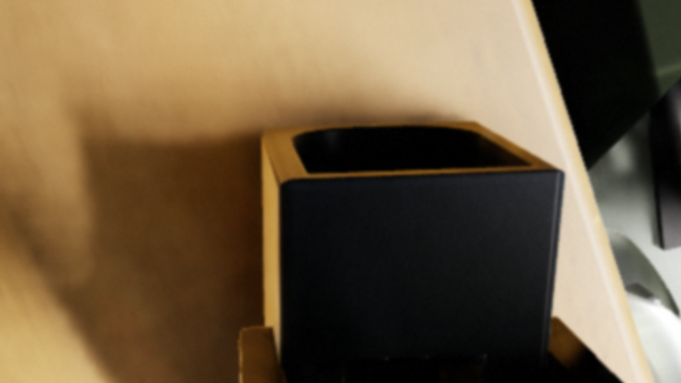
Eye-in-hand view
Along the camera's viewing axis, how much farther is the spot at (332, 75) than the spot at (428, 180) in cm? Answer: roughly 4.0 cm
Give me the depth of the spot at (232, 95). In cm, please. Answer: roughly 17.6 cm
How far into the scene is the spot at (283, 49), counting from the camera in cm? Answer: roughly 17.5 cm
